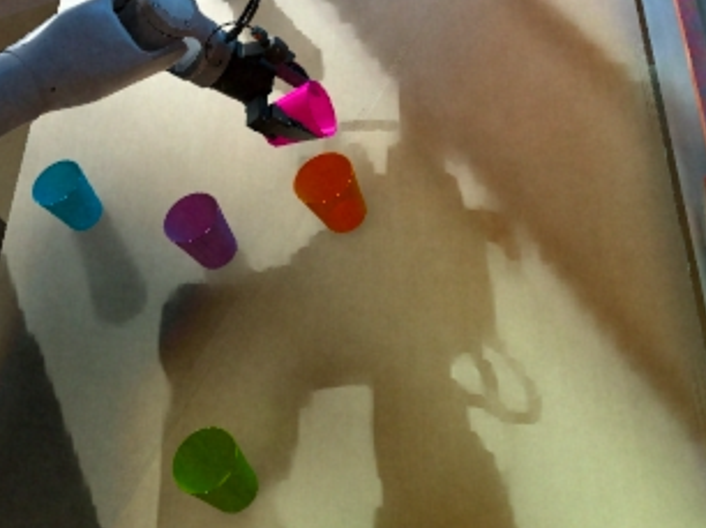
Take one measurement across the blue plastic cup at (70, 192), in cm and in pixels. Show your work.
Real size ≈ 10.2 cm
Endpoints: (41, 172), (101, 215)
Size in the image = √((101 − 41)² + (215 − 172)²) = 74 px
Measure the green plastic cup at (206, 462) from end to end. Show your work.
Real size ≈ 9.5 cm
Endpoints: (190, 435), (235, 511)
Size in the image = √((235 − 190)² + (511 − 435)²) = 88 px
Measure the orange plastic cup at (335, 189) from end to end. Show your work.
Real size ≈ 9.9 cm
Endpoints: (307, 161), (364, 218)
Size in the image = √((364 − 307)² + (218 − 161)²) = 81 px
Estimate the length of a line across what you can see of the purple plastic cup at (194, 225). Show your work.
Real size ≈ 10.1 cm
Endpoints: (181, 198), (217, 269)
Size in the image = √((217 − 181)² + (269 − 198)²) = 80 px
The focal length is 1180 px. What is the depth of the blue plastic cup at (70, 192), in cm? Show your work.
Depth = focal length × real size / size in the image = 1180 × 10.2 / 74 = 162.6 cm
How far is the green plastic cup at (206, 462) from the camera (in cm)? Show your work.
Depth = focal length × real size / size in the image = 1180 × 9.5 / 88 = 127.4 cm
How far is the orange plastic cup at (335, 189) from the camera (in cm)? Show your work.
Depth = focal length × real size / size in the image = 1180 × 9.9 / 81 = 144.2 cm
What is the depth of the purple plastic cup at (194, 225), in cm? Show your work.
Depth = focal length × real size / size in the image = 1180 × 10.1 / 80 = 149.0 cm
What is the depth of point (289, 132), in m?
1.483
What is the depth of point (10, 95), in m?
1.259
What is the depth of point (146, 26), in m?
1.376
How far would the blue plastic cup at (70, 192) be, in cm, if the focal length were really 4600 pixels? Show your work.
Depth = focal length × real size / size in the image = 4600 × 10.2 / 74 = 634.1 cm
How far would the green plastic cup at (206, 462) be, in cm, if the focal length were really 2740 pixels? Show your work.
Depth = focal length × real size / size in the image = 2740 × 9.5 / 88 = 295.8 cm
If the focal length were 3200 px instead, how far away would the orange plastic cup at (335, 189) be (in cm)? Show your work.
Depth = focal length × real size / size in the image = 3200 × 9.9 / 81 = 391.1 cm
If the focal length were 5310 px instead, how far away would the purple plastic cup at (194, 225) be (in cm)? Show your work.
Depth = focal length × real size / size in the image = 5310 × 10.1 / 80 = 670.4 cm
